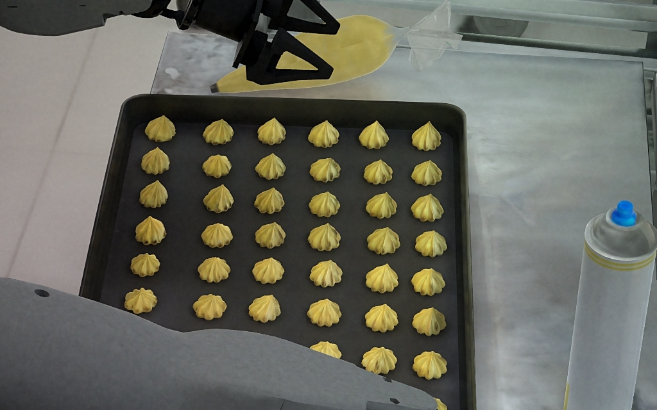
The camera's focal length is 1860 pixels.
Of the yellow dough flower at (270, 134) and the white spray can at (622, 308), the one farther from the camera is the yellow dough flower.
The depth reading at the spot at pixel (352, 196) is 2.07 meters.
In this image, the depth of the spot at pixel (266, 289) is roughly 1.95 meters.
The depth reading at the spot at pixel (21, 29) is 2.01 meters.
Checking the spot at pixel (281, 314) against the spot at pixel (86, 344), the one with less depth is the spot at pixel (86, 344).
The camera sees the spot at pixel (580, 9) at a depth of 2.30 meters.
